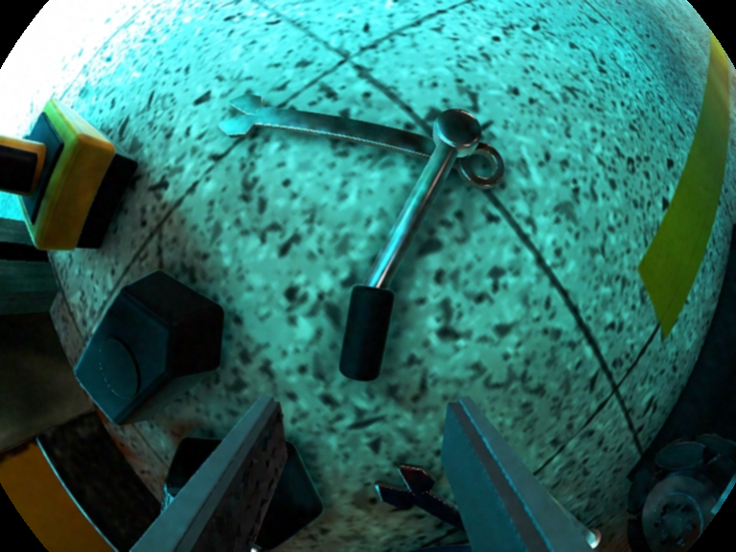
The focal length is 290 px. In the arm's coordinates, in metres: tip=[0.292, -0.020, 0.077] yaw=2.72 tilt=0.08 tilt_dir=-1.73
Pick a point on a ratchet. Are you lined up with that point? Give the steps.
Ratchet: at (448, 138)
Where the gripper would land: (369, 365)
Gap right in the picture: about 0.041 m
Gap up in the picture: about 0.113 m
Picture right, in the arm's axes = (cos(yaw), sin(yaw)) = (cos(2.72), sin(2.72)) = (-0.912, 0.409)
Picture up, in the arm's axes = (-sin(yaw), cos(yaw)) = (-0.409, -0.912)
Move = gap right * picture right + gap up * picture up = 0.041 * (-0.912, 0.409) + 0.113 * (-0.409, -0.912) = (-0.084, -0.086) m
New position = tip + move = (0.292, -0.020) + (-0.084, -0.086) = (0.208, -0.106) m
Length of the move = sqrt((-0.084)^2 + (-0.086)^2) = 0.120 m
Lined up (within 0.02 m)? 0.120 >= 0.02, so no
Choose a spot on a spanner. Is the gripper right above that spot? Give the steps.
Spanner: at (423, 145)
Where the gripper would land: (369, 365)
Gap right in the picture: about 0.031 m
Gap up in the picture: about 0.115 m
Picture right, in the arm's axes = (cos(yaw), sin(yaw)) = (cos(2.72), sin(2.72)) = (-0.912, 0.409)
Picture up, in the arm's axes = (-sin(yaw), cos(yaw)) = (-0.409, -0.912)
Move = gap right * picture right + gap up * picture up = 0.031 * (-0.912, 0.409) + 0.115 * (-0.409, -0.912) = (-0.075, -0.092) m
New position = tip + move = (0.292, -0.020) + (-0.075, -0.092) = (0.217, -0.112) m
Length of the move = sqrt((-0.075)^2 + (-0.092)^2) = 0.119 m
Lined up (within 0.02 m)? 0.119 >= 0.02, so no
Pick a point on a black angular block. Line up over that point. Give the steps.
Black angular block: at (149, 349)
Where the gripper would land: (369, 365)
Gap right in the picture: about -0.109 m
Gap up in the picture: about 0.006 m
Picture right, in the arm's axes = (cos(yaw), sin(yaw)) = (cos(2.72), sin(2.72)) = (-0.912, 0.409)
Picture up, in the arm's axes = (-sin(yaw), cos(yaw)) = (-0.409, -0.912)
Move = gap right * picture right + gap up * picture up = -0.109 * (-0.912, 0.409) + 0.006 * (-0.409, -0.912) = (0.097, -0.050) m
New position = tip + move = (0.292, -0.020) + (0.097, -0.050) = (0.389, -0.070) m
Length of the move = sqrt(0.097^2 + (-0.050)^2) = 0.109 m
Lined up before moving (within 0.02 m)? 0.109 >= 0.02, so no
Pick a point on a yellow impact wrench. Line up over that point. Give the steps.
Yellow impact wrench: at (70, 166)
Where the gripper would land: (369, 365)
Gap right in the picture: about -0.174 m
Gap up in the picture: about 0.108 m
Picture right, in the arm's axes = (cos(yaw), sin(yaw)) = (cos(2.72), sin(2.72)) = (-0.912, 0.409)
Picture up, in the arm's axes = (-sin(yaw), cos(yaw)) = (-0.409, -0.912)
Move = gap right * picture right + gap up * picture up = -0.174 * (-0.912, 0.409) + 0.108 * (-0.409, -0.912) = (0.115, -0.170) m
New position = tip + move = (0.292, -0.020) + (0.115, -0.170) = (0.407, -0.190) m
Length of the move = sqrt(0.115^2 + (-0.170)^2) = 0.205 m
Lined up before moving (within 0.02 m)? 0.205 >= 0.02, so no
